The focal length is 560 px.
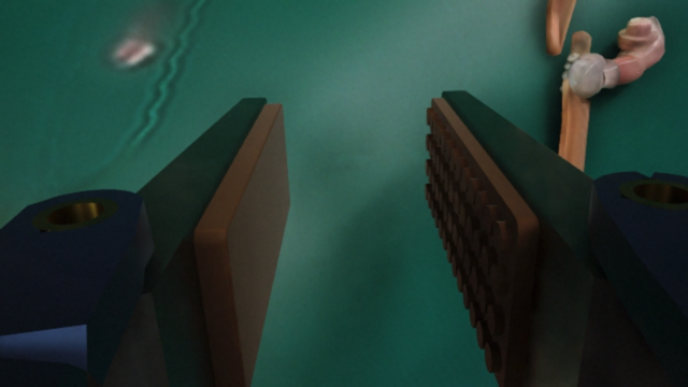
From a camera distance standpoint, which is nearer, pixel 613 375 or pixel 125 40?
pixel 613 375

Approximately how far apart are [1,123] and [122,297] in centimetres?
12.3

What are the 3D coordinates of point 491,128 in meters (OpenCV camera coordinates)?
(0.020, -0.009, 0.076)

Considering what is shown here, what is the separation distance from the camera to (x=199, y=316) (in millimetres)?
52

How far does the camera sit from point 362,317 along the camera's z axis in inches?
5.19

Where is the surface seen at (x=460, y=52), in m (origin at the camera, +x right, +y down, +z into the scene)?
(0.029, -0.035, 0.138)

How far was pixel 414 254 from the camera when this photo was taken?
0.133 m

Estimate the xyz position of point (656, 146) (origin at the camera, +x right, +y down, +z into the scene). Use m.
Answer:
(0.077, -0.011, 0.137)

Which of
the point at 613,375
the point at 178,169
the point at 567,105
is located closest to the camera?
the point at 613,375

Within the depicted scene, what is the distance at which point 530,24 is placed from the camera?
138mm

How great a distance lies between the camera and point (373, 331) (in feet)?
0.432

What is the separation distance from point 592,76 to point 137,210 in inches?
4.45

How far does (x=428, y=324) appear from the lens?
13.2cm

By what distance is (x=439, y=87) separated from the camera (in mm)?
137

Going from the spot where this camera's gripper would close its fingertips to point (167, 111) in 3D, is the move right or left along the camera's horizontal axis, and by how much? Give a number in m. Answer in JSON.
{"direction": "left", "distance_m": 0.045}

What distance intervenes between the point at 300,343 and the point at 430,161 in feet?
0.188

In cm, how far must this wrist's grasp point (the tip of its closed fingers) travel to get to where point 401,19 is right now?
5.2

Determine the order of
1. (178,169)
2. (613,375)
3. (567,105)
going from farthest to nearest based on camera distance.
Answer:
(567,105) > (178,169) > (613,375)

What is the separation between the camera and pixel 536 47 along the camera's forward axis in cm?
13.8

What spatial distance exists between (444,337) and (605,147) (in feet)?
0.200

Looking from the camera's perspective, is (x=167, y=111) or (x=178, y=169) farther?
(x=167, y=111)

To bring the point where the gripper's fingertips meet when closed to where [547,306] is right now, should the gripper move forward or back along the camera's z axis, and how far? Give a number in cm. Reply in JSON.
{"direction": "back", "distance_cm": 5.3}

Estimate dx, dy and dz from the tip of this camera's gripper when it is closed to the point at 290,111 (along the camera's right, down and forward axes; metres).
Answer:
(-0.015, -0.013, 0.033)

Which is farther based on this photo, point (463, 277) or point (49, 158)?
point (49, 158)

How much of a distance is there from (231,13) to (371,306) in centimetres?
7.9

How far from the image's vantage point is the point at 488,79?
0.137 meters

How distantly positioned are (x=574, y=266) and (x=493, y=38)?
0.349ft
